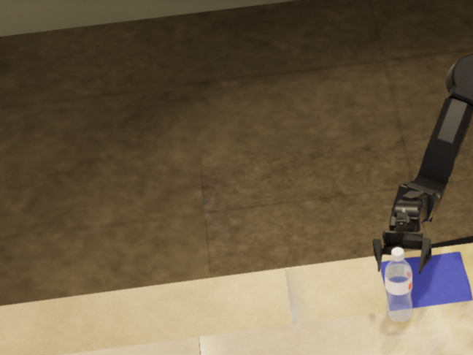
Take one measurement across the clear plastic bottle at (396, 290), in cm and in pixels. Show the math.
Actual size ≈ 6.3 cm
Edge pixels: (386, 290), (411, 290)
Size in the image = 411 − 386 = 25 px
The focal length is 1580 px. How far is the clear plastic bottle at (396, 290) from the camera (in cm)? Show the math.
Distance from the camera = focal length × actual size / size in the image = 1580 × 6.3 / 25 = 398.2 cm
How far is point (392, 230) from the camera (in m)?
4.03
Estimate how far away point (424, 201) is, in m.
4.17
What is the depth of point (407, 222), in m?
4.00
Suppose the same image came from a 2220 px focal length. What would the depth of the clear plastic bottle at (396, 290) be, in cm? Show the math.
Distance from the camera = focal length × actual size / size in the image = 2220 × 6.3 / 25 = 559.4 cm
